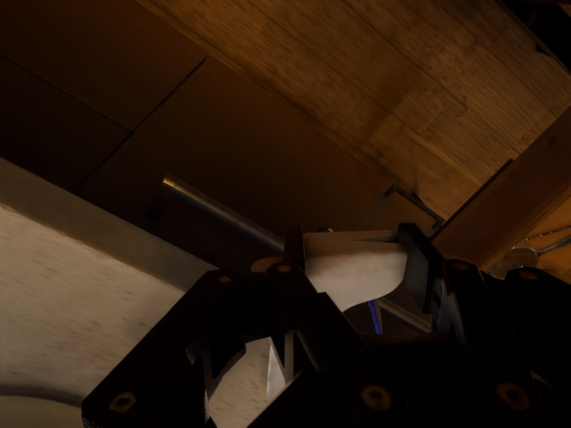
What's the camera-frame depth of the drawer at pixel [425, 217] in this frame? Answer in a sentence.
The depth at the drawer at pixel [425, 217] is 1007 mm.
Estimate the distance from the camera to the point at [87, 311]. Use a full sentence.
The camera's distance to the point at [87, 311] comes out to 222 mm.
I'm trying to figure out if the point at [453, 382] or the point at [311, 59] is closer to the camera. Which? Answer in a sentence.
Between the point at [453, 382] and the point at [311, 59], the one that comes first in depth is the point at [453, 382].
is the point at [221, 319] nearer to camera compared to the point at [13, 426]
Yes
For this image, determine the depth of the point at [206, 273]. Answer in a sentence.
In camera coordinates, the point at [206, 273] has a depth of 120 mm.
